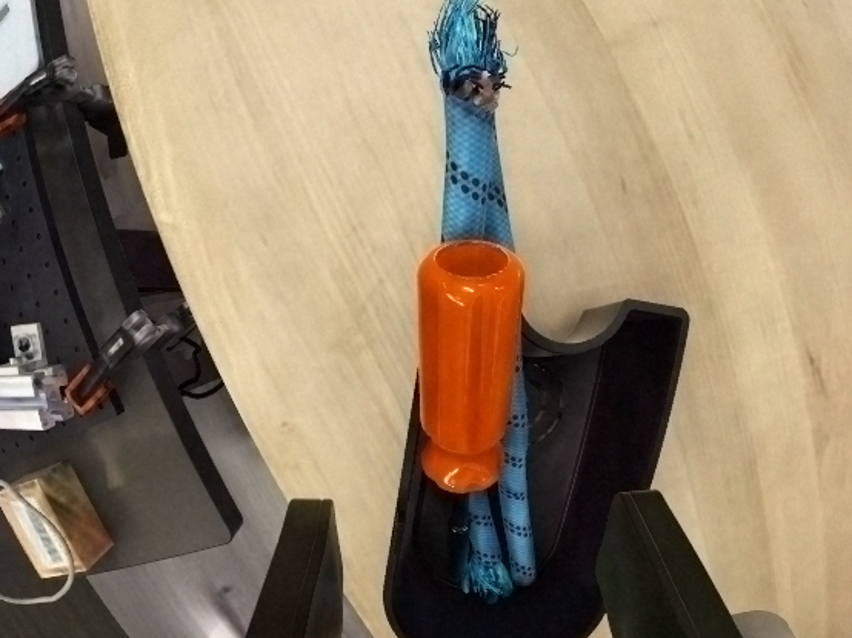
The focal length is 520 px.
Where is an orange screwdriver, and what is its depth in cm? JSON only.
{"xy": [460, 305], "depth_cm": 12.9}
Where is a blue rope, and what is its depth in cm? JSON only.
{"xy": [465, 196], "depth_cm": 14.3}
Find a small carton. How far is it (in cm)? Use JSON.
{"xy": [57, 486], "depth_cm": 35.8}
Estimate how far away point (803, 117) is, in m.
0.222
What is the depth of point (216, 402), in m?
1.121
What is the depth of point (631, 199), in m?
0.229
